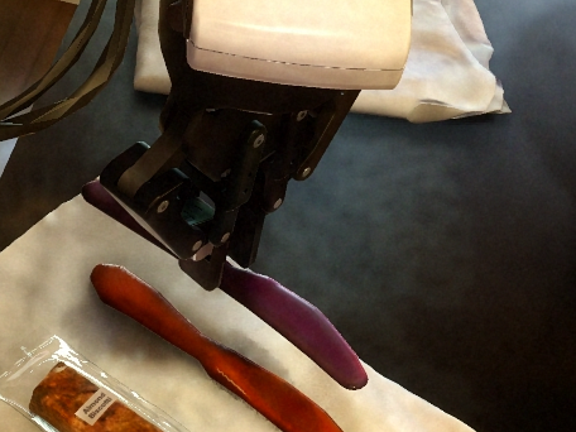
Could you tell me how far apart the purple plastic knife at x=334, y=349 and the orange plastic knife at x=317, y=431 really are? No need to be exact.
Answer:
7 centimetres
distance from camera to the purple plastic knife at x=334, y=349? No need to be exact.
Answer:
48 centimetres
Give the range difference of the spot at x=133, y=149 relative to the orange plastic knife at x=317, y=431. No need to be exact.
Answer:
-12 centimetres
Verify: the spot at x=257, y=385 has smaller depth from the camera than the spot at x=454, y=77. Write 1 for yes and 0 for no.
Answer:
1
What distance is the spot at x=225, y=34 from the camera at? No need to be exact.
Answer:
31 centimetres
